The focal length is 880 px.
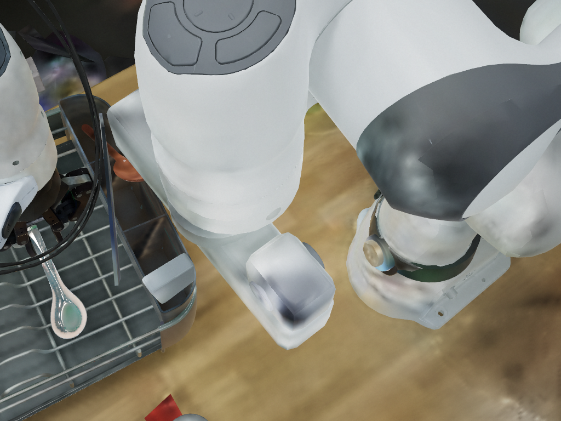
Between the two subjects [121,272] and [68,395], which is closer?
[68,395]

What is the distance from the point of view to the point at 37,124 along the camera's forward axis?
28.30 inches

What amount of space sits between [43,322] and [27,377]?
0.219ft

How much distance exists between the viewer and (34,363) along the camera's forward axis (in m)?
1.047

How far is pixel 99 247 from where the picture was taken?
1.112m

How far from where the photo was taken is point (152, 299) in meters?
1.003

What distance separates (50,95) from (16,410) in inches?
22.76

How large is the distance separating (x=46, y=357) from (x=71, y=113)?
29.9cm

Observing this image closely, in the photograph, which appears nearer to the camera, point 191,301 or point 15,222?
point 15,222

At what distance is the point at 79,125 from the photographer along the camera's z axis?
3.676 ft

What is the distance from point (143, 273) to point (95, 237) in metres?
0.167

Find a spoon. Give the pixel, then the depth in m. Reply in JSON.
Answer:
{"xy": [61, 320], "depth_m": 1.044}

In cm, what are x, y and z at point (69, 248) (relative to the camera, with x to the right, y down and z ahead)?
(-26.5, 4.8, 110.9)

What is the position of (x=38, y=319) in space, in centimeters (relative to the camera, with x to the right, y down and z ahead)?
(-29.4, 13.2, 106.9)

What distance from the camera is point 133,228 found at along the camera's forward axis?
100.1 cm

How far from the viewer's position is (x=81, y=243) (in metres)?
1.113

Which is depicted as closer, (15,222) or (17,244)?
(15,222)

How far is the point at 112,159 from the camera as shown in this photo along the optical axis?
1048 millimetres
